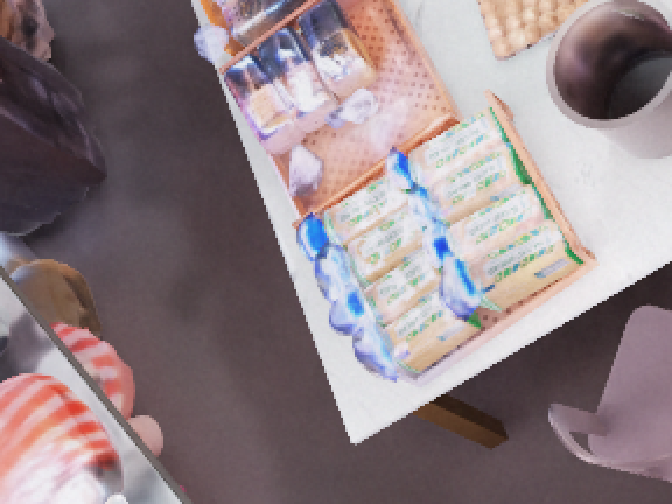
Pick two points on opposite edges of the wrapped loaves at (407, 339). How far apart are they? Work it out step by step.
Actual span ≈ 29.9 cm
Opposite edges: (354, 355), (478, 319)
Span in pixels = √((478 − 354)² + (355 − 319)²) = 129 px
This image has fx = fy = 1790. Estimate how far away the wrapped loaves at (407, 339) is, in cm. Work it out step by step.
Depth = focal length × actual span / span in pixels = 1790 × 29.9 / 129 = 414.9 cm
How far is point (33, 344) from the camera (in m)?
4.80
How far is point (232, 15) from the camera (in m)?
4.70
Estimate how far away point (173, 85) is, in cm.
579.1
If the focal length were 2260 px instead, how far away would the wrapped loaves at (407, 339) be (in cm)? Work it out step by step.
Depth = focal length × actual span / span in pixels = 2260 × 29.9 / 129 = 523.8 cm
